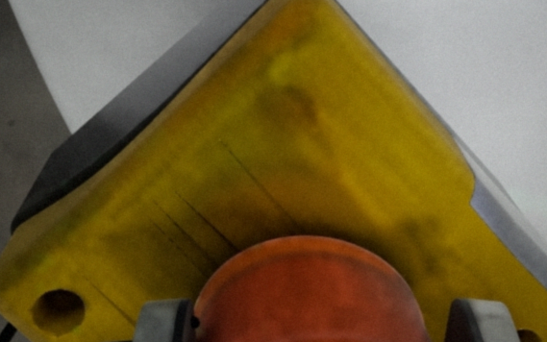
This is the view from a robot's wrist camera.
The spot at (302, 102) lies at roughly 117 millimeters from the camera.
Of the spot at (102, 235) and the spot at (110, 71), the one with the larger depth is the spot at (110, 71).
From where the picture was taken, the spot at (157, 260) is about 124 millimeters away.
The depth of the spot at (142, 46) is 259 millimeters.
